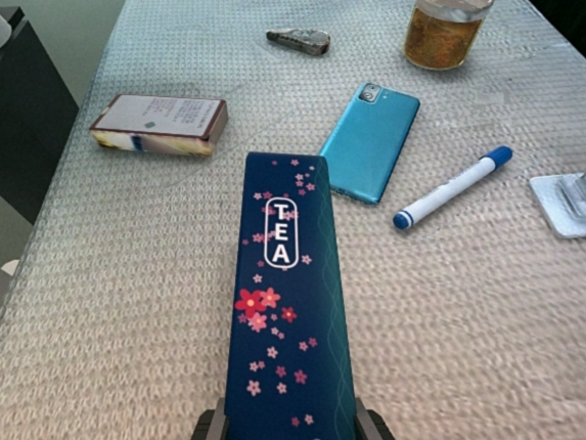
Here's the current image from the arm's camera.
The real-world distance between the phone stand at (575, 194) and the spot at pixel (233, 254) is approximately 28 cm.
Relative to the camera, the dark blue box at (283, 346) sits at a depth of 15 cm.
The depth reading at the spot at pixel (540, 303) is 25 cm.
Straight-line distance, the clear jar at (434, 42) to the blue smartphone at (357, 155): 18 cm.
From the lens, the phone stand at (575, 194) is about 29 cm away.
